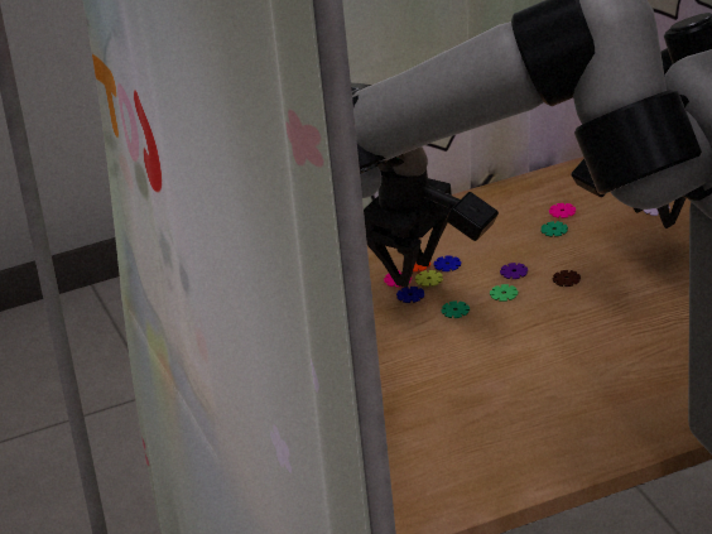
- closer to viewer the surface at (580, 130) vs the surface at (123, 351): The surface at (580, 130)
- the surface at (481, 317) depth beyond the surface at (374, 191): 1.5 feet
- range to the surface at (575, 405): 7.1 feet
